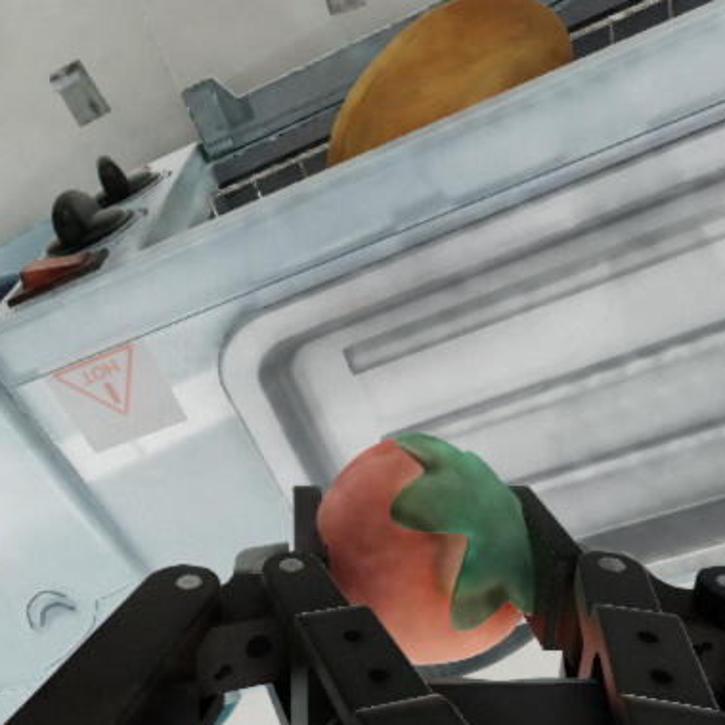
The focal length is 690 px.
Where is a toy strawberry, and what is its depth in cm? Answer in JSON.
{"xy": [454, 513], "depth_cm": 12.6}
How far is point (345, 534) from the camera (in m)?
0.131
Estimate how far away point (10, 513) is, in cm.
22.7
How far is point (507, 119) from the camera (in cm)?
16.2
